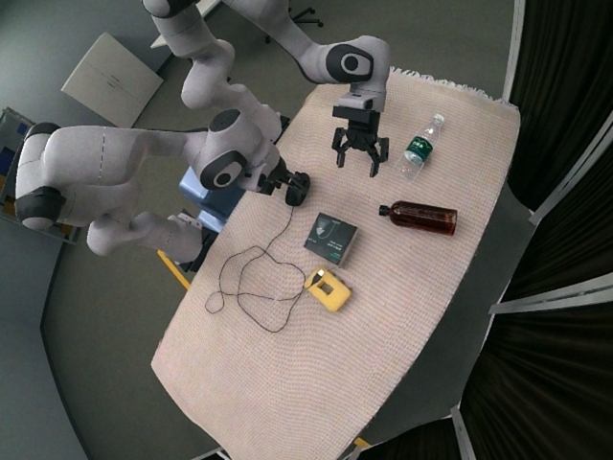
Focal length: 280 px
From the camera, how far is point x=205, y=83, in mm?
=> It's about 633 millimetres away.
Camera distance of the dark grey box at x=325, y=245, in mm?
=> I'd estimate 685 millimetres.
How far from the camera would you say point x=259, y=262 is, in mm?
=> Estimated at 831 millimetres.
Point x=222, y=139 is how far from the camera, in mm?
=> Approximately 524 millimetres.
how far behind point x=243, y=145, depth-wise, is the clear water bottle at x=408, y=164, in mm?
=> By about 108 millimetres.
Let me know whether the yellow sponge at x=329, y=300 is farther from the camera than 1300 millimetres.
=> No
